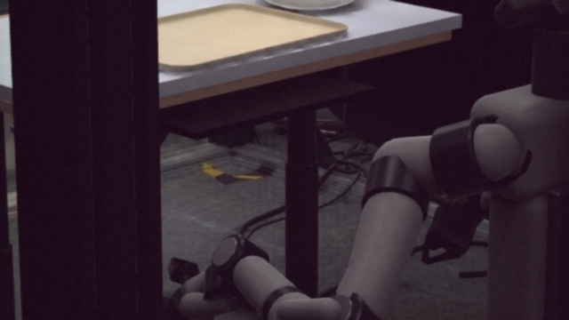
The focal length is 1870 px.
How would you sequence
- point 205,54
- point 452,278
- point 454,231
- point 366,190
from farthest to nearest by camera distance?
point 452,278 → point 454,231 → point 205,54 → point 366,190

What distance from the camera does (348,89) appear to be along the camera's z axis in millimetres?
2929

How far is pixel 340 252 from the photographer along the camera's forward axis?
377.7 centimetres

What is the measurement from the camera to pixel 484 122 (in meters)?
2.427

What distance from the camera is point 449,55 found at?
4.125 meters

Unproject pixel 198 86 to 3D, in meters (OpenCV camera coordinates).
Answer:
(-0.123, -0.105, 2.681)

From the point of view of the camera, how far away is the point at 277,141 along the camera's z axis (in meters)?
4.568

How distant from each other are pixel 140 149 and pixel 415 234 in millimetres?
1035

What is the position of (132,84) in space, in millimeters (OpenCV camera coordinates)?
(-114, -57, 1401)

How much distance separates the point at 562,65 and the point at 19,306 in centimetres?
139.6

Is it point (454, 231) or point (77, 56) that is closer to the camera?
point (77, 56)

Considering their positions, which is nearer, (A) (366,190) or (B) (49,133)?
(B) (49,133)

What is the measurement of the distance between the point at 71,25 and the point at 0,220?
1.531 m

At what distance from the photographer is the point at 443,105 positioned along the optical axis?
164.75 inches

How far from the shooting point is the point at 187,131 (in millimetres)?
2704

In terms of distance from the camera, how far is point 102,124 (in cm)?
137.5

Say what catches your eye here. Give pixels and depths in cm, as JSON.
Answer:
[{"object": "beige rectangular tray", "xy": [220, 42], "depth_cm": 285.6}]

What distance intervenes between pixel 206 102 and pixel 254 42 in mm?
118
